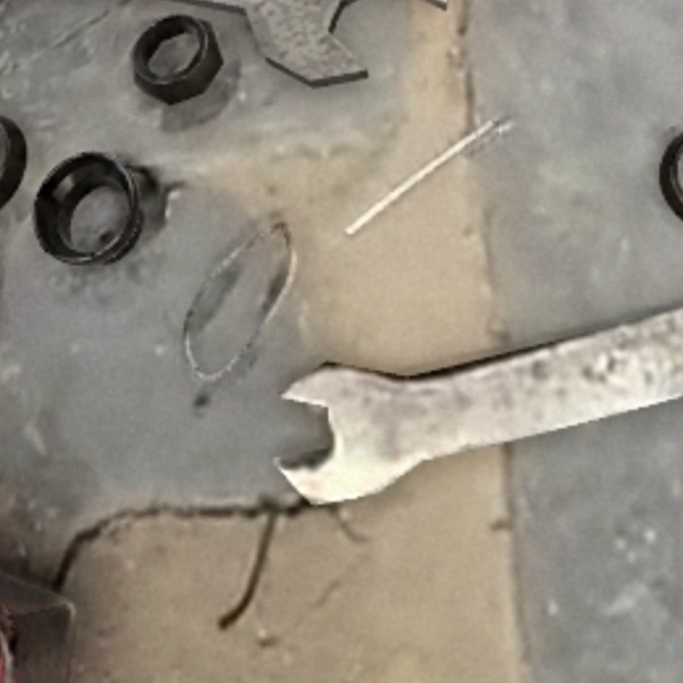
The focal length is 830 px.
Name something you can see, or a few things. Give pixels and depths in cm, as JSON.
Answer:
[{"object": "long silver wrench", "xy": [437, 424], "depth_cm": 23.8}, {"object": "large grey wrench", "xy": [295, 17], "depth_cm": 27.3}]

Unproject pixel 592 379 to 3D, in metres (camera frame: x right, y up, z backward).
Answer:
(0.073, -0.012, -0.233)

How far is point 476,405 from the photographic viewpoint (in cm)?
23.7

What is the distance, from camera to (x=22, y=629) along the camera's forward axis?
20.9 centimetres

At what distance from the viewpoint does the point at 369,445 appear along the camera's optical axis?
240mm

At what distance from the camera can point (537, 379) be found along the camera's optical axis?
0.23m

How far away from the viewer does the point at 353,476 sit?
23.9cm

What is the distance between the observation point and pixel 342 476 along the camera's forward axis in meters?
0.24

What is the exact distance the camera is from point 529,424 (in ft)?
0.77

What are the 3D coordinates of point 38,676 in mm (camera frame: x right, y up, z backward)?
(-91, -98, -221)

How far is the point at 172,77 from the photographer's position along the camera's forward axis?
0.27 meters
